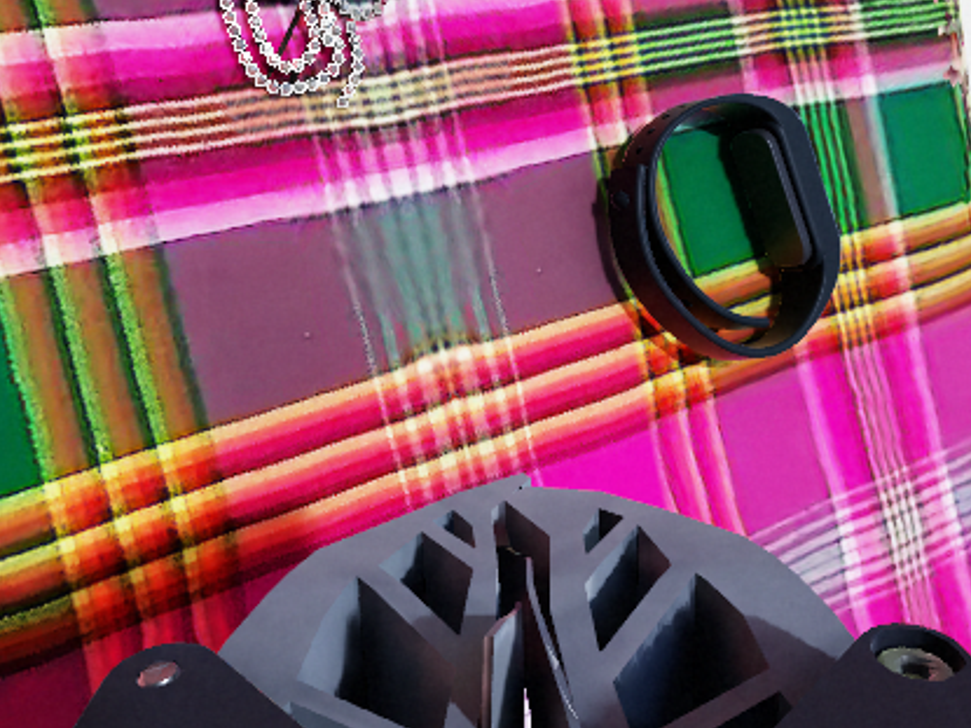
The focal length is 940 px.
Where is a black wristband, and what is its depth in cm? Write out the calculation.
Position in the image: (794, 249)
Opposite edges: (682, 103), (763, 357)
Span in the image = sqrt((763 - 682)^2 + (357 - 103)^2) = 267 px
Real span ≈ 6.4 cm
Distance = focal length * real span / span in the image = 940 * 6.4 / 267 = 22.5 cm
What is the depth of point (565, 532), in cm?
9.9
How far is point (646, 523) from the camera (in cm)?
10.1
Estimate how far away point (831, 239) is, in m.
0.239
